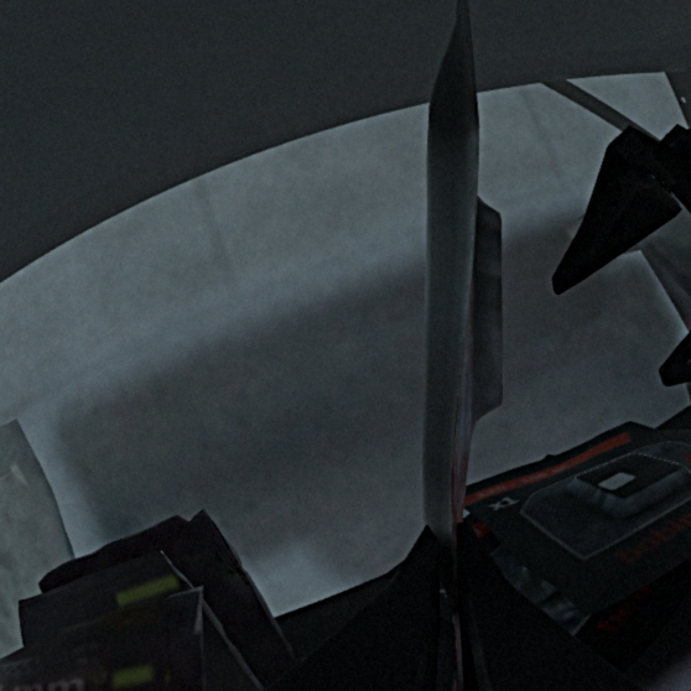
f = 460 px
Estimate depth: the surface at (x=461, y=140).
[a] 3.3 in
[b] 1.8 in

[a] 3.3 in

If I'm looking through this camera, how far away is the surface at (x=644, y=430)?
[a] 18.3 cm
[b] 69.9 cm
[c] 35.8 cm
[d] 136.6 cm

[c] 35.8 cm

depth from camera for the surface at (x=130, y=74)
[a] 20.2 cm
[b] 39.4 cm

[a] 20.2 cm

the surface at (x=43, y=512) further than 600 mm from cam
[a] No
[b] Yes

[a] No

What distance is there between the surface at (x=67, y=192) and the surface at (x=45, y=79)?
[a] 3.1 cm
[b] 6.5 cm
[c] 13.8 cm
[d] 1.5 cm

[c] 13.8 cm

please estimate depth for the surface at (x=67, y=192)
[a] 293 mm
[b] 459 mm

[a] 293 mm

